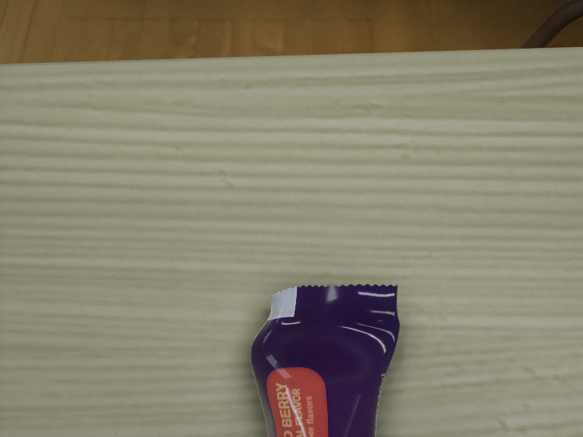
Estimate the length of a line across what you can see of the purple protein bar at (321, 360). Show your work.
True size ≈ 4.2 cm
Edge pixels: (251, 360), (391, 360)
Apparent size = 391 - 251 = 140 px
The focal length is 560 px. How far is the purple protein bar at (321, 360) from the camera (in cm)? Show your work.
Depth = focal length × true size / apparent size = 560 × 4.2 / 140 = 16.8 cm
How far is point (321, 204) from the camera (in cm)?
20.8
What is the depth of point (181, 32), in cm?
113.0
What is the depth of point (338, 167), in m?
0.21
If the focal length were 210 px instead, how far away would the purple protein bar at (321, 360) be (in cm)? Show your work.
Depth = focal length × true size / apparent size = 210 × 4.2 / 140 = 6.3 cm
